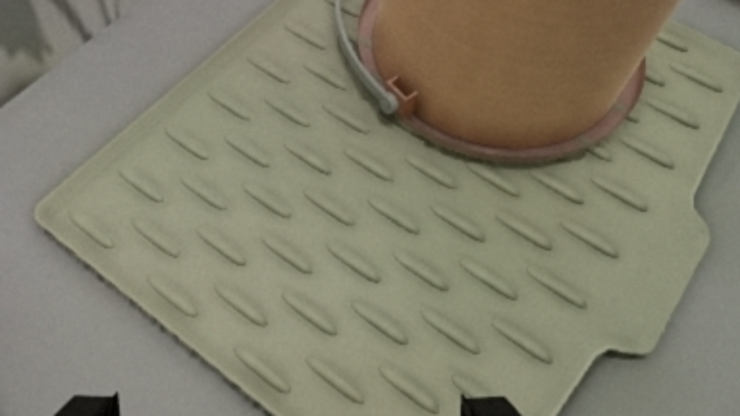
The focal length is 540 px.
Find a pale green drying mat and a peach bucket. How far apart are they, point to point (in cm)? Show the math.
Pale green drying mat: pixel (318, 205), depth ≈ 32.7 cm
Peach bucket: pixel (532, 47), depth ≈ 27.7 cm
Gap in the image plane ≈ 13.2 cm
Depth gap = 32.7 - 27.7 = 5.0 cm
Straight-line distance = √(gap in the image plane² + depth gap²) = √(13.2² + 5.0²) = 14.1 cm
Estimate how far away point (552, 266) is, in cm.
31.3
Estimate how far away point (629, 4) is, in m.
0.257
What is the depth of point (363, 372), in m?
0.287
